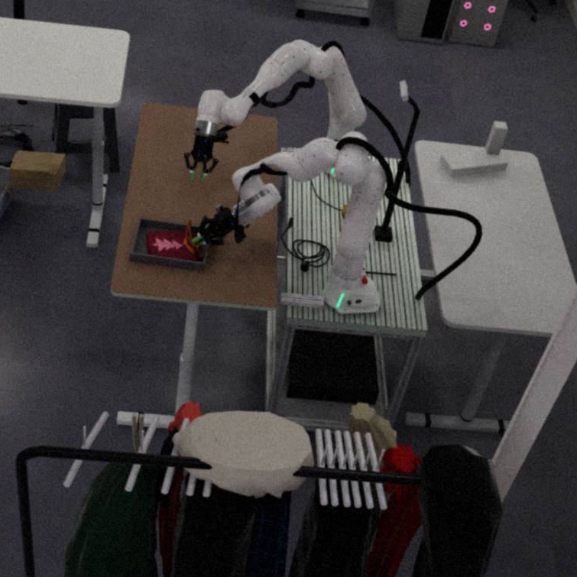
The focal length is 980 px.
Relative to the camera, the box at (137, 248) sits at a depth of 12.0 ft.
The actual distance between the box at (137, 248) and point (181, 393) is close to 2.3 ft.
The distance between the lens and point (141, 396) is 14.2 ft.
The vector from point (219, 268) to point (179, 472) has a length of 4.5 ft.
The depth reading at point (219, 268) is 12.0 ft.
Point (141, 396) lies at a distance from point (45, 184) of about 4.2 ft.
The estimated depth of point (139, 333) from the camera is 15.0 ft.
